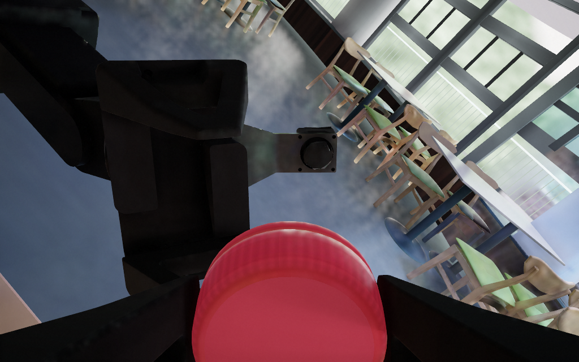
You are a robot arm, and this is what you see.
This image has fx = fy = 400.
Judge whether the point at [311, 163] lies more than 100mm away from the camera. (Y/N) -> Y.
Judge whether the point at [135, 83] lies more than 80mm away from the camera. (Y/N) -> Y.
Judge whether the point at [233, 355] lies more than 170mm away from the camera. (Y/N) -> N.
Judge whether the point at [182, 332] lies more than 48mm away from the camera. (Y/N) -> Y.
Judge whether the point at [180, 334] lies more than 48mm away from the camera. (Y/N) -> Y.
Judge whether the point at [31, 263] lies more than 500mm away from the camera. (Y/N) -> Y.
